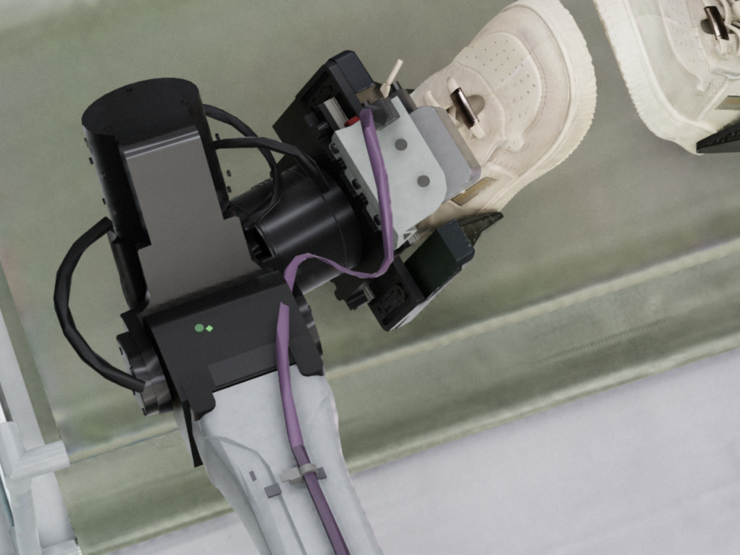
Q1. Out of pixel (277, 274) and pixel (580, 322), which one is the farther away?
A1. pixel (580, 322)

Q2. Out of pixel (544, 417) and pixel (581, 46), which one is the farther away?
A2. pixel (544, 417)

Q3. Depth to pixel (214, 5), please. Use meters.
A3. approximately 1.93 metres

Q4. What depth does the camera see pixel (557, 295) at (meters)?
A4. approximately 1.88 metres

Q5. Estimate depth: pixel (711, 28). Use meters.
A5. approximately 1.80 metres

